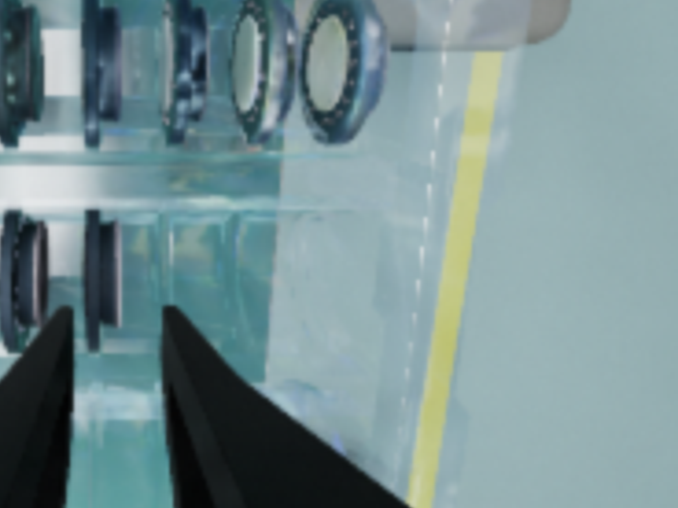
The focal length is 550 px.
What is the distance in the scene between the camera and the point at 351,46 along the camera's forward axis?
0.13 m

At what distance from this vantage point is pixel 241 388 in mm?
79

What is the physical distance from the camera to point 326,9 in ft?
0.45

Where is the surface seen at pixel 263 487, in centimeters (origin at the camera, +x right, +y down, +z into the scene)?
(-0.9, 2.3, 5.9)

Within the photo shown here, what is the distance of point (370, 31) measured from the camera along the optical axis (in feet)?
0.40

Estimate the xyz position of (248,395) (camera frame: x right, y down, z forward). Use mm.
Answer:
(-14, 18, 77)

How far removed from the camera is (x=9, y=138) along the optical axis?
102mm

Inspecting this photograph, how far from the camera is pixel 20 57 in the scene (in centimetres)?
9.6

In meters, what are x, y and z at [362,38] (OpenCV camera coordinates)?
(0.002, -0.046, 0.121)

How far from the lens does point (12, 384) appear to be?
6.8 cm

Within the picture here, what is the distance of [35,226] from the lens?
0.12 metres

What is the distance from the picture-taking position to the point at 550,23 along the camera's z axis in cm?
78.9
